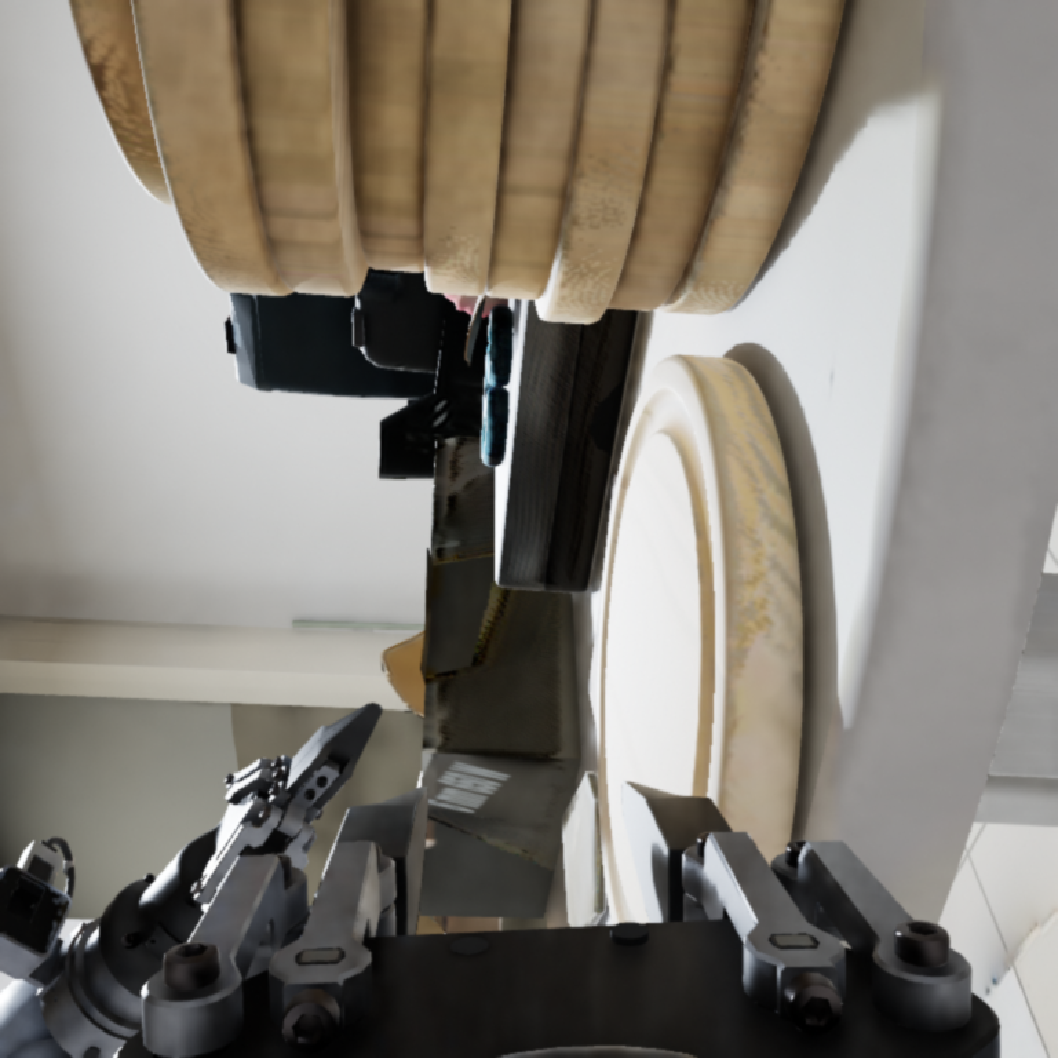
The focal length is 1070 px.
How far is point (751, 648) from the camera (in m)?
0.250
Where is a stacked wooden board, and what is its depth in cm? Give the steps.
Location: (730, 245)
Opposite edges: (724, 146), (800, 170)
Size in the image = sqrt((800 - 724)^2 + (170 - 146)^2) = 80 px
True size: about 2.0 cm
Distance from the camera = focal length * true size / size in the image = 1070 * 2.0 / 80 = 26.8 cm
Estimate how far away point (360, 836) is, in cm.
17.7
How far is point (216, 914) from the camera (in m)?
0.127
